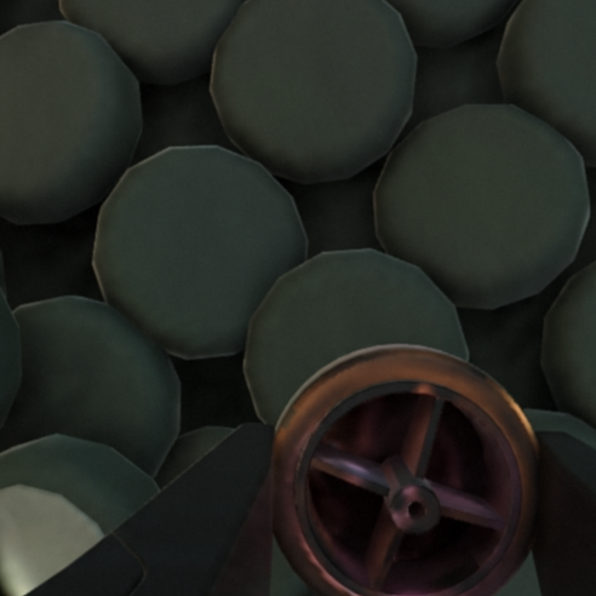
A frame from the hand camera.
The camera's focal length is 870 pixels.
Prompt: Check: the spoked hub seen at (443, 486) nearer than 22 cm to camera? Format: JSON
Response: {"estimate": true}

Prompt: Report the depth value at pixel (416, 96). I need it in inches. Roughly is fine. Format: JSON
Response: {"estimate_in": 8}

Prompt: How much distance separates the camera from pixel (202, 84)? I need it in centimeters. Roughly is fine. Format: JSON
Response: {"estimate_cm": 20}

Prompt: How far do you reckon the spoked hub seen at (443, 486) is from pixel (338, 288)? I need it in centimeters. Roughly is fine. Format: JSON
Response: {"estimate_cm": 6}

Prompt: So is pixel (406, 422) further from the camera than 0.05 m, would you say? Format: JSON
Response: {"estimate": true}

